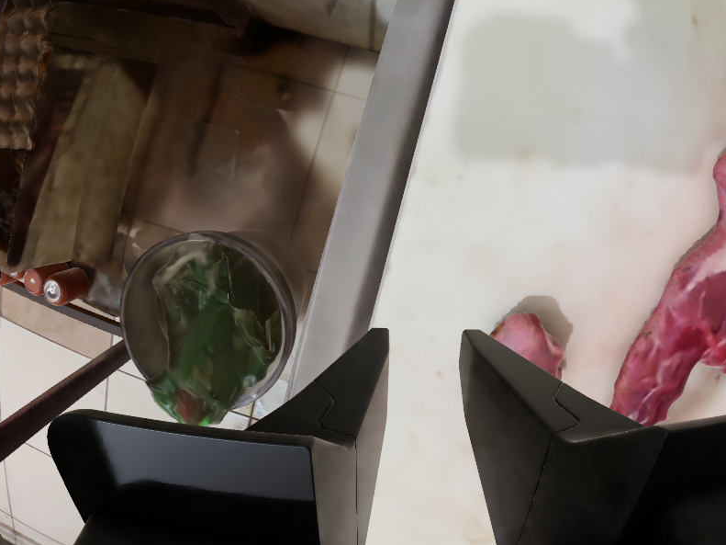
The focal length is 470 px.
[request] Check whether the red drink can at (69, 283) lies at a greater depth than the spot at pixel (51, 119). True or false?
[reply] true
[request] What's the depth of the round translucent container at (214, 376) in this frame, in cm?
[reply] 73.1 centimeters
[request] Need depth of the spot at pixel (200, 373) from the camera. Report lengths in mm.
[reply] 715 millimeters
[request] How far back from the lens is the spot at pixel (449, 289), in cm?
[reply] 23.7 centimeters
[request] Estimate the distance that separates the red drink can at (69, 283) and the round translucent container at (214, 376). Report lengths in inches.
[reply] 19.6 inches
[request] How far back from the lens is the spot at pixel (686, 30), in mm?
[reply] 209 millimeters
